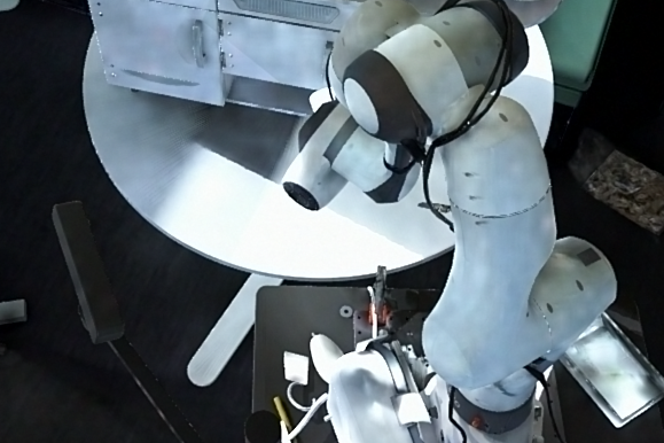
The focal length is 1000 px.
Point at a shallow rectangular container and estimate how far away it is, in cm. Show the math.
Pixel: (623, 385)
Opposite edges: (588, 394), (638, 350)
Size in pixels = sqrt((638 - 588)**2 + (394 - 350)**2) = 67 px
True size ~ 10.4 cm
Depth = focal length * true size / size in pixels = 1000 * 10.4 / 67 = 155.2 cm
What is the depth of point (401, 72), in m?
1.07
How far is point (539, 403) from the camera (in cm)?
146.7
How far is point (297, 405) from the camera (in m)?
1.52
